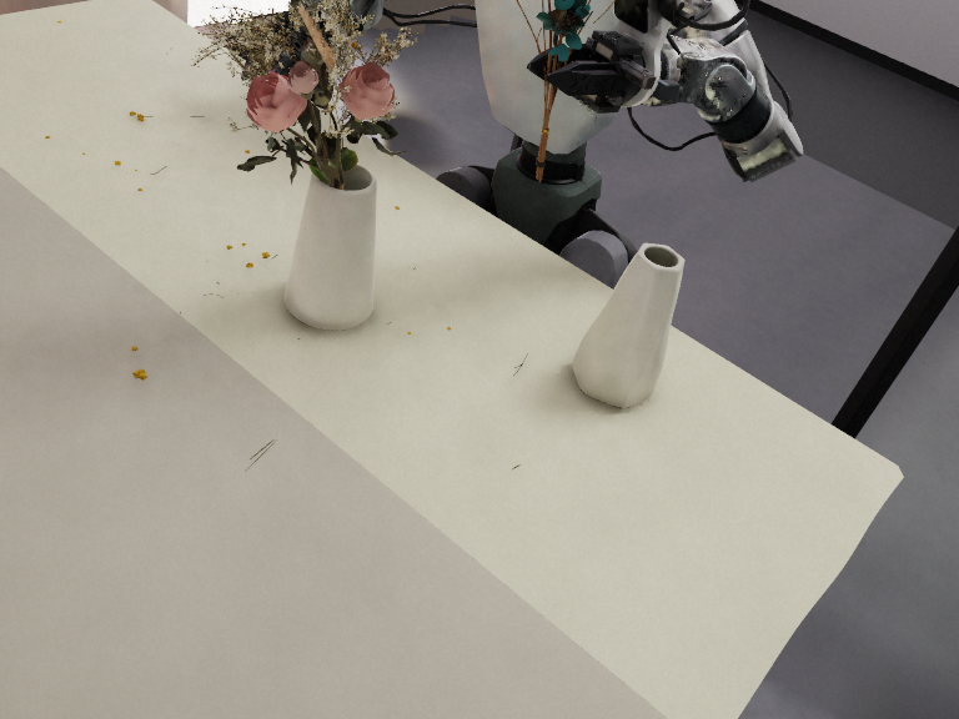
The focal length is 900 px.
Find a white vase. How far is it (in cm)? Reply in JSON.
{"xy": [623, 361], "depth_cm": 79.4}
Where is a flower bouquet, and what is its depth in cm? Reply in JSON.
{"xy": [568, 11], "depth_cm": 69.4}
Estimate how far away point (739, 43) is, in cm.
93.3
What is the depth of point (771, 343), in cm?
235.6
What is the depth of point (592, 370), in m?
0.810
